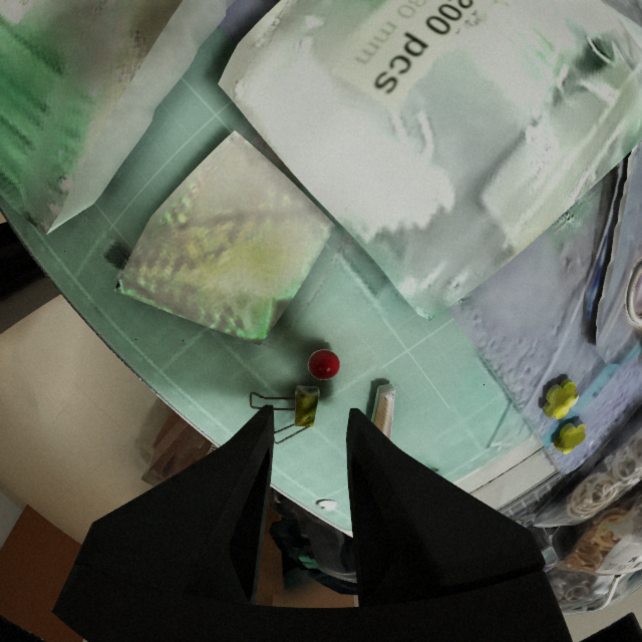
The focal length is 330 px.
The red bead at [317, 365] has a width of 0.010 m.
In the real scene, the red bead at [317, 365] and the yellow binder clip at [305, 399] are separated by 0.017 m, point to point.
